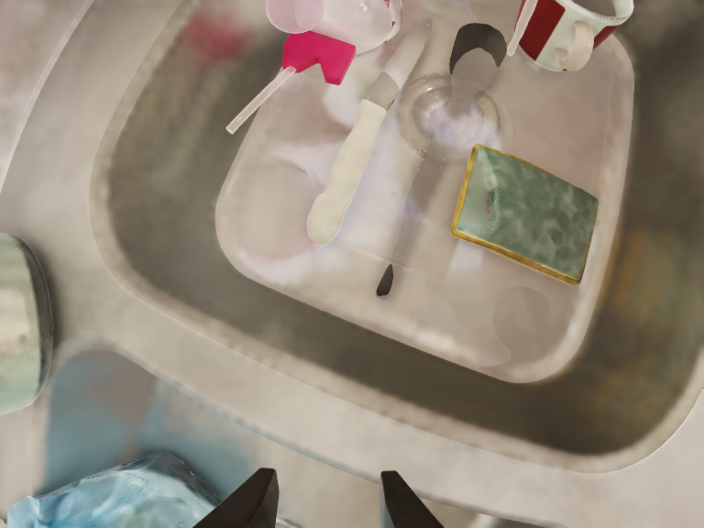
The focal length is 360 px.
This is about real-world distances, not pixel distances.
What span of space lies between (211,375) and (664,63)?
408 mm

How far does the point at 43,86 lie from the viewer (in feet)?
0.539

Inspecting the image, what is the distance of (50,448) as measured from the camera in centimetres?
15.9

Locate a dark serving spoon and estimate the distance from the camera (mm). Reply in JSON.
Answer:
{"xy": [474, 36], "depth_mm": 262}

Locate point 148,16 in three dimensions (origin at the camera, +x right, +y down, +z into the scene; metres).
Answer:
(-0.122, -0.149, 0.158)

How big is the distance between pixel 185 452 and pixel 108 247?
221 mm

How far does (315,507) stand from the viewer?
263mm

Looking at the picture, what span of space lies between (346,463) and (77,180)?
0.194m

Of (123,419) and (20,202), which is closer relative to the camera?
(20,202)

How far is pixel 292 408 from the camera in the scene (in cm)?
13.4

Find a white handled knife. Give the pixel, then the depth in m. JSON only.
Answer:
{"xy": [383, 93], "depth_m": 0.267}

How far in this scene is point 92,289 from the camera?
147 millimetres

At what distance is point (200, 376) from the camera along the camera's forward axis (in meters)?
0.139

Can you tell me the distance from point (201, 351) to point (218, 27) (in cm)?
19.7

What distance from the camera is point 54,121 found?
0.159m

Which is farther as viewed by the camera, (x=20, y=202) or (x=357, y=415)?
(x=20, y=202)

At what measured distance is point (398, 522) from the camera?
60 mm

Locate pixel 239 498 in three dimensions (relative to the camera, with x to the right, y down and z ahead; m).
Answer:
(-0.025, 0.052, 0.067)

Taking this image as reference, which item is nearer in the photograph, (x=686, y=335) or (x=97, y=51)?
(x=686, y=335)
